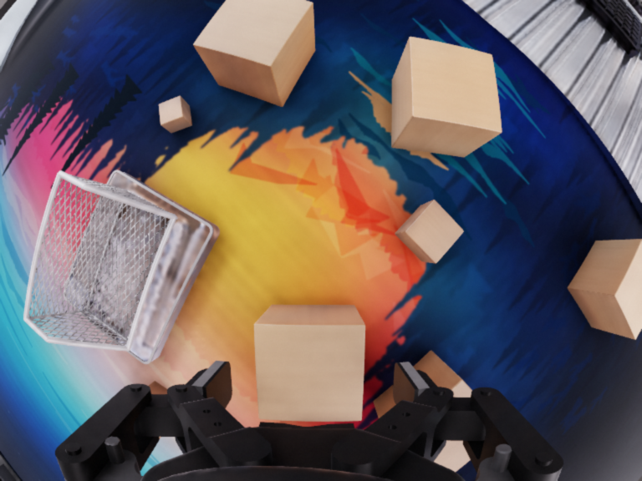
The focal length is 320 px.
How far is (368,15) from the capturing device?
0.746 feet

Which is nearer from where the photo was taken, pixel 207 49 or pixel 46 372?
pixel 207 49

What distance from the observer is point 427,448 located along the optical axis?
86 millimetres

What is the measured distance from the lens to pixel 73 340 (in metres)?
0.163

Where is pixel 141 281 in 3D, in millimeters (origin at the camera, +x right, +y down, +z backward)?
(-132, 30, -206)

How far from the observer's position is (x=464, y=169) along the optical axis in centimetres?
22.3

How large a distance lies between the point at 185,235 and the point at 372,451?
0.188 meters

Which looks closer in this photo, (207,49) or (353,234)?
(207,49)

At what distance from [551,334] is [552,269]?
5.8 cm

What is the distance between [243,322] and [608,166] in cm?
37.3

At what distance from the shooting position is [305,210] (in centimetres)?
22.3

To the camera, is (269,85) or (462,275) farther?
(462,275)

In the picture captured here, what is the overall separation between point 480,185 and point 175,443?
336mm

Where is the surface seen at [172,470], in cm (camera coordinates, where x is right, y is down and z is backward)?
(-3.8, 5.8, -5.9)

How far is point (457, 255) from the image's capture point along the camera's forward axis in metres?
0.222

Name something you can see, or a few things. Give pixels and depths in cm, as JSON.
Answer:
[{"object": "mesh holder", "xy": [74, 180], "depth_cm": 14.1}, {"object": "large wooden block", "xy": [314, 382], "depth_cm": 16.2}, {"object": "tiny wooden block", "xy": [176, 110], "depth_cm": 20.7}]

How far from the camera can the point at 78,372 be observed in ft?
0.726

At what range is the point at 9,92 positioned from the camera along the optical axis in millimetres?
230
